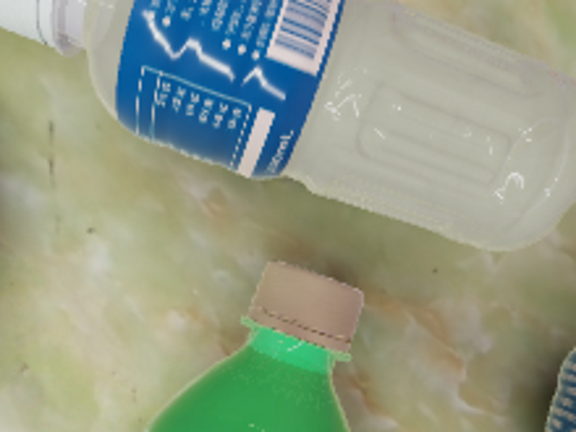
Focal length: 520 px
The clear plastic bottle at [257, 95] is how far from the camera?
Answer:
The depth is 126 millimeters.
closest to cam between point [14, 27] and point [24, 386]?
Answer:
Point [14, 27], I think.
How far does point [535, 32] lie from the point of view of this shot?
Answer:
Looks like 206 millimeters.
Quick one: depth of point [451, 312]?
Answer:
Roughly 190 millimeters from the viewpoint.
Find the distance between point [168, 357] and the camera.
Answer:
Looks like 173 millimeters.
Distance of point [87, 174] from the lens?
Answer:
175 millimeters or so.
